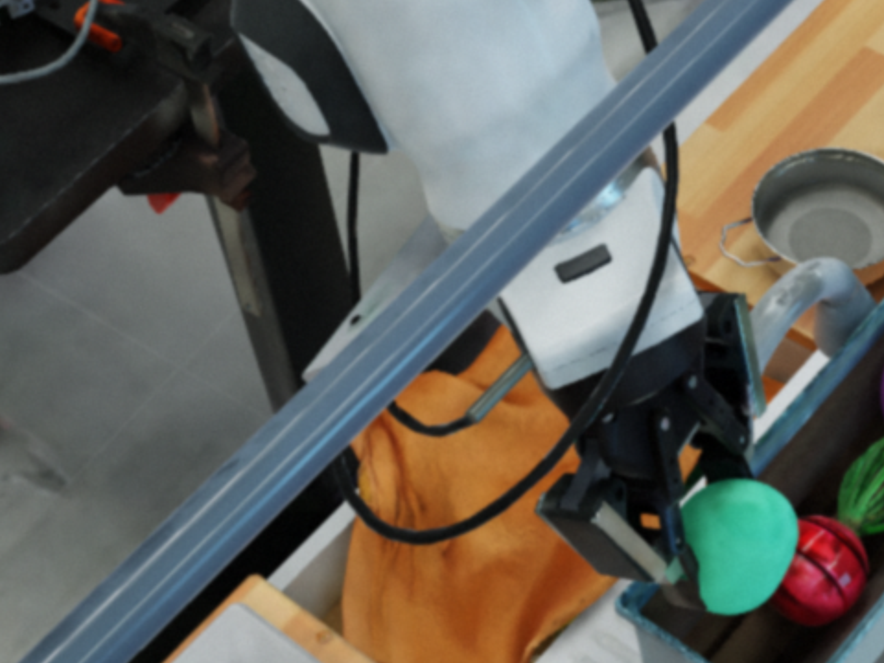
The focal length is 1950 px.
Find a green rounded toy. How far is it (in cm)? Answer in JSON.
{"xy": [744, 527], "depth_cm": 84.5}
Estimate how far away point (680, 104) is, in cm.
61.9
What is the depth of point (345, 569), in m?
1.180
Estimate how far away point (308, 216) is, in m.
1.523
